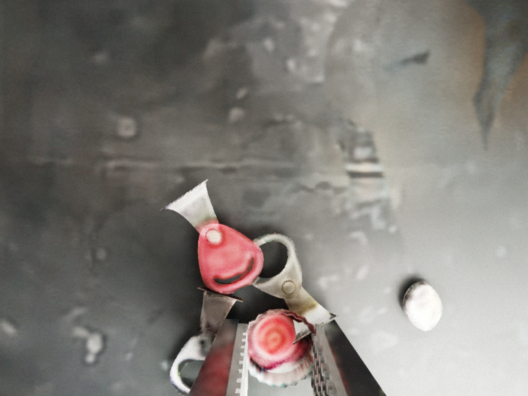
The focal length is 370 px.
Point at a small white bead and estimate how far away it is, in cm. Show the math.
Location: (423, 298)
Endpoints: (407, 290), (438, 321)
Apparent size = √((438 − 407)² + (321 − 290)²) = 44 px
Actual size ≈ 1.4 cm
Distance from the camera = focal length × actual size / apparent size = 370 × 1.4 / 44 = 11.8 cm
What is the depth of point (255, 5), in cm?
11.5
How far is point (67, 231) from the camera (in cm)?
12.1
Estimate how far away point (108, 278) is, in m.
0.122
